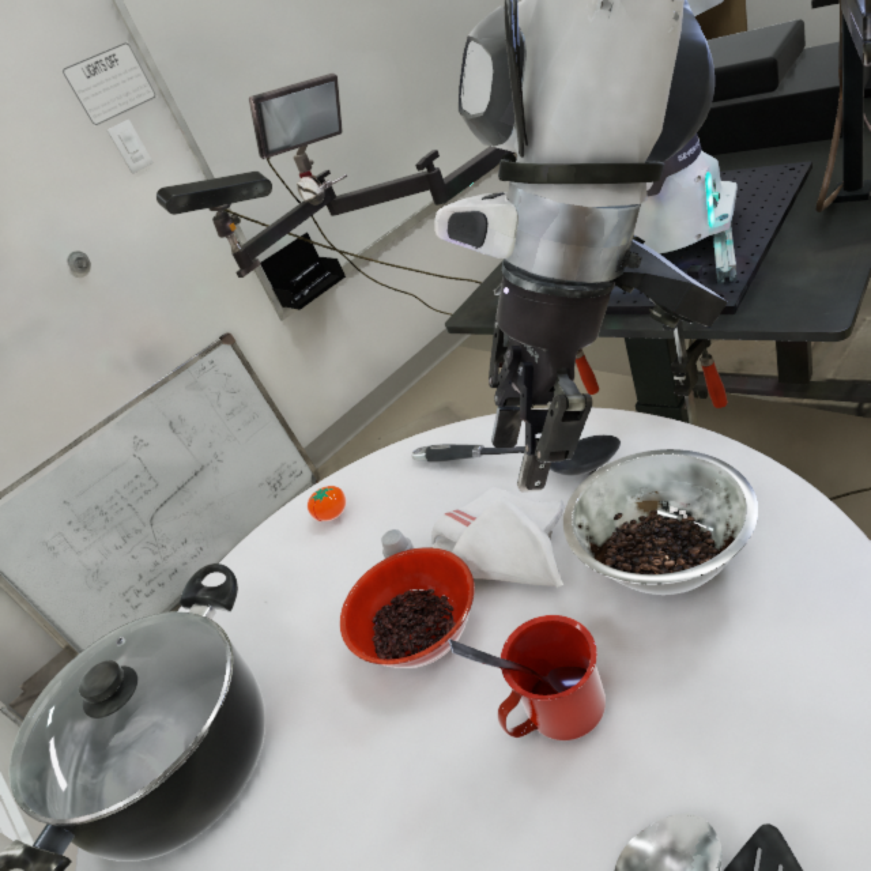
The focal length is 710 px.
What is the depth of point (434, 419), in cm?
252.1
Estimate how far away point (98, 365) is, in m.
1.934
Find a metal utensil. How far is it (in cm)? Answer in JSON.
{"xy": [558, 683], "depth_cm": 69.7}
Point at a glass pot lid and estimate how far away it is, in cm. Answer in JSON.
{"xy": [153, 686], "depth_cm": 72.9}
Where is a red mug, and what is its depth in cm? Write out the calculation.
Position in the image: (542, 647)
Edges: (549, 737), (557, 615)
Size in the image = √((557 - 549)² + (737 - 615)²) = 122 px
Real size ≈ 11.4 cm
Distance = focal length · real size / size in the image = 710 · 11.4 / 122 = 66.3 cm
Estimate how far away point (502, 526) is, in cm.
84.7
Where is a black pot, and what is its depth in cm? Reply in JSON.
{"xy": [238, 753], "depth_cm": 72.6}
